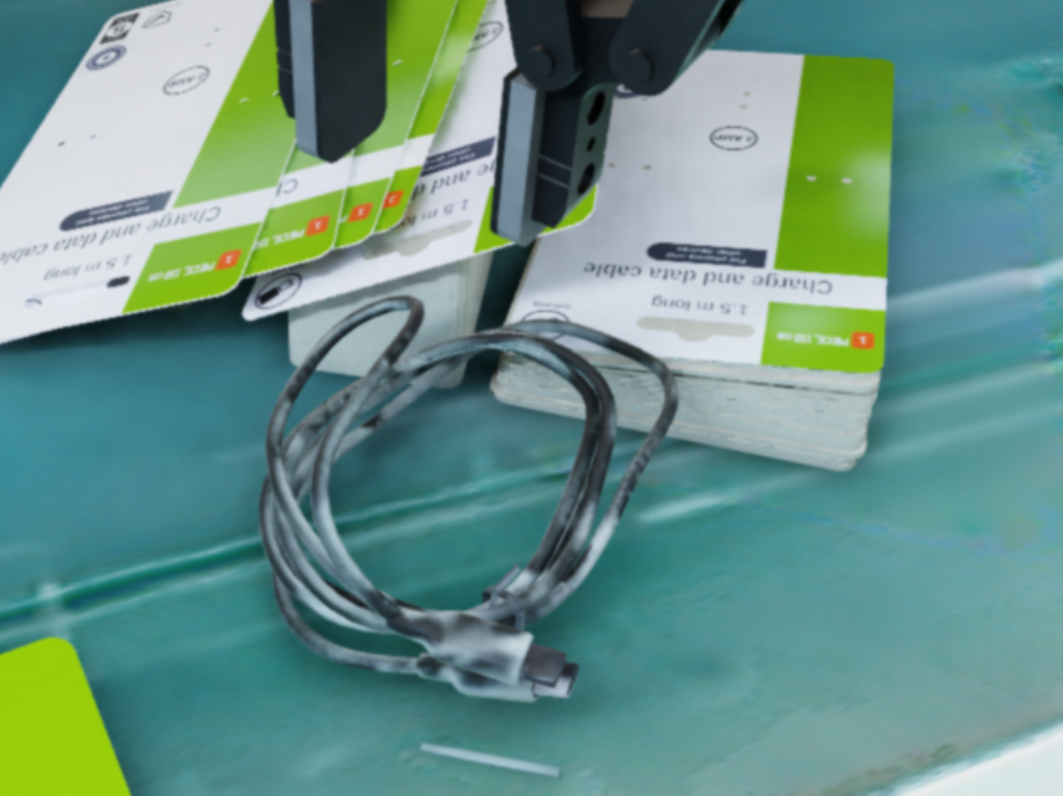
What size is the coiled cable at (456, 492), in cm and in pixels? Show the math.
Real span: about 7.8 cm
Edge pixels: (265, 445), (613, 531)
Span in pixels = sqrt((613 - 265)^2 + (531 - 445)^2) = 358 px
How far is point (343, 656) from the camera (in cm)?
32.5
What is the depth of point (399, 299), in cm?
35.1
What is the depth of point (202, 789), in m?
0.307
